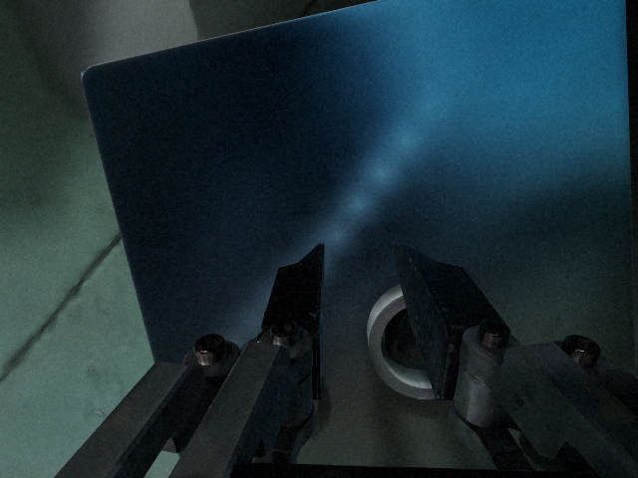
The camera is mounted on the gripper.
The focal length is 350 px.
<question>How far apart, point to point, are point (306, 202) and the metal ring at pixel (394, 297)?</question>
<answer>about 6.5 cm</answer>
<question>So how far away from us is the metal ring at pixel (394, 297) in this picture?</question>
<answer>about 15.8 cm</answer>
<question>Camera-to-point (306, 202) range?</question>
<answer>about 18.3 cm</answer>
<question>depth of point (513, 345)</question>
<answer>about 6.3 cm</answer>
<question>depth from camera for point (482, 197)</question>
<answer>about 17.5 cm</answer>
